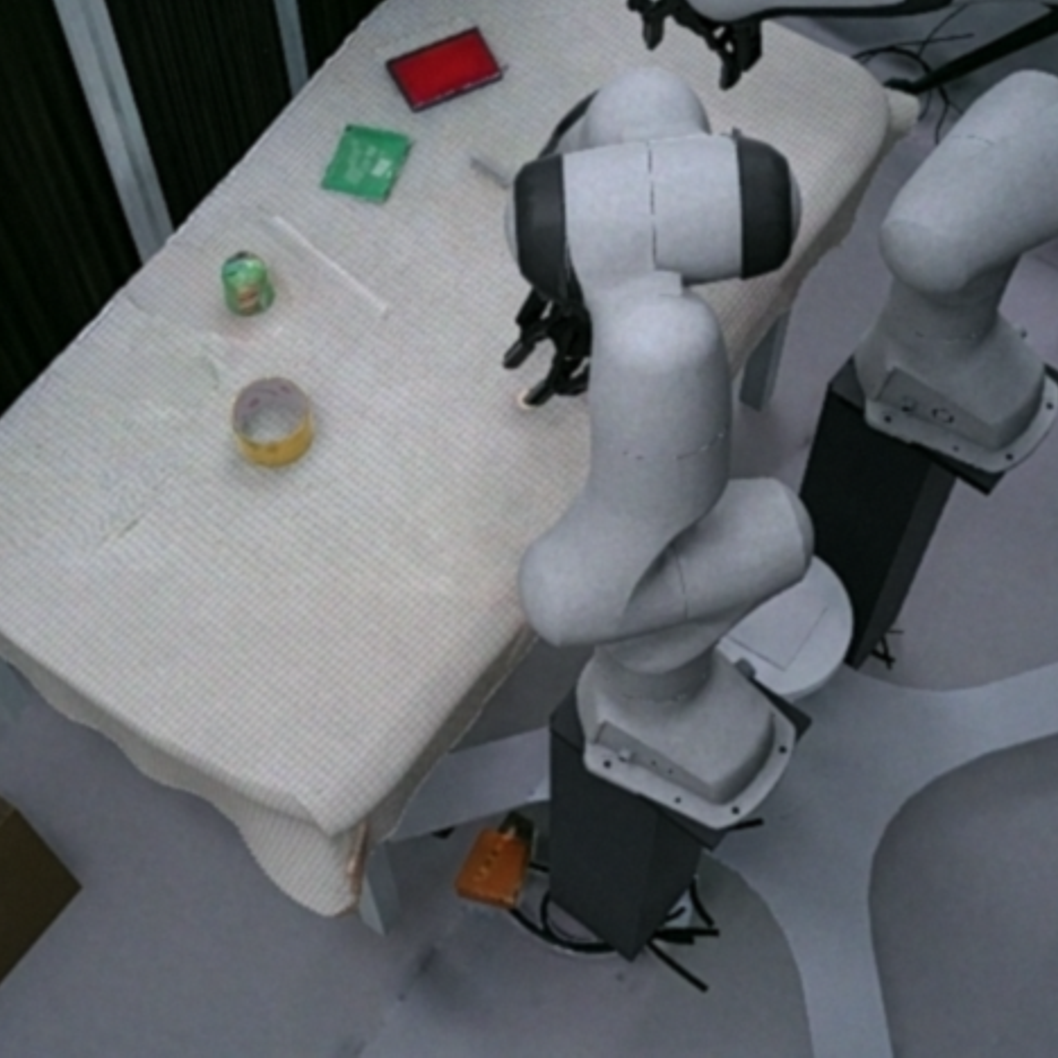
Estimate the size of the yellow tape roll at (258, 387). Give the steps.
True size ≈ 10.0 cm
Edge pixels: (258, 380), (286, 465)
Size in the image = √((286 - 258)² + (465 - 380)²) = 89 px
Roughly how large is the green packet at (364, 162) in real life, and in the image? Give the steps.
True size ≈ 8.1 cm
Edge pixels: (334, 155), (397, 170)
Size in the image = √((397 - 334)² + (170 - 155)²) = 65 px
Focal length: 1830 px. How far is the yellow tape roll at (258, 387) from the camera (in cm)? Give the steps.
Distance = focal length · true size / size in the image = 1830 · 10.0 / 89 = 205.6 cm
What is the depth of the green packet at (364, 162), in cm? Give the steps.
Distance = focal length · true size / size in the image = 1830 · 8.1 / 65 = 228.0 cm
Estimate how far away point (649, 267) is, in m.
1.340
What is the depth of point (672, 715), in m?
1.732
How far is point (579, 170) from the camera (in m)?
1.341
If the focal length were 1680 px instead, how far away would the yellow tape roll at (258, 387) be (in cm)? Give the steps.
Distance = focal length · true size / size in the image = 1680 · 10.0 / 89 = 188.8 cm
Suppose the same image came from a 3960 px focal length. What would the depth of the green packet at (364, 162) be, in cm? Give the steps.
Distance = focal length · true size / size in the image = 3960 · 8.1 / 65 = 493.5 cm
